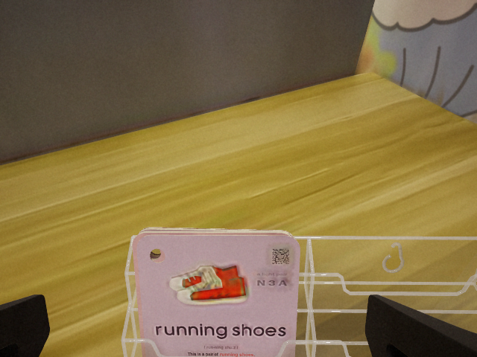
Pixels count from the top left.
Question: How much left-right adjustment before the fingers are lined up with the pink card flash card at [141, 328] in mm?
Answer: 41 mm left.

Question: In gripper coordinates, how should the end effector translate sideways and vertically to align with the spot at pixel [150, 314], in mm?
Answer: 35 mm left and 44 mm down.

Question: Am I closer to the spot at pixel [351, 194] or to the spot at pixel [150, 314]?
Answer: The spot at pixel [150, 314].

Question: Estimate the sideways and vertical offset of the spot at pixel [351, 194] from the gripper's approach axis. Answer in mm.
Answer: 125 mm right and 37 mm down.

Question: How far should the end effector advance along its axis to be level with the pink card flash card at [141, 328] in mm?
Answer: 59 mm.

